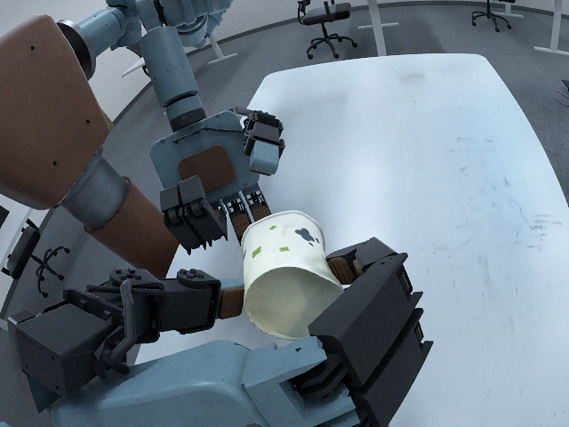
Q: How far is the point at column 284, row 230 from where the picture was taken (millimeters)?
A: 184 millimeters
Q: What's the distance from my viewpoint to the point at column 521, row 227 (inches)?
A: 12.7 inches
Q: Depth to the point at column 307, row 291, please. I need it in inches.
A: 6.0 inches
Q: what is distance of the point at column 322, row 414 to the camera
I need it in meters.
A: 0.062 meters
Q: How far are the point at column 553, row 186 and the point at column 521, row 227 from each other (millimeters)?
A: 132 millimeters
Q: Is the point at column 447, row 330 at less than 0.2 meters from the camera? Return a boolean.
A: false
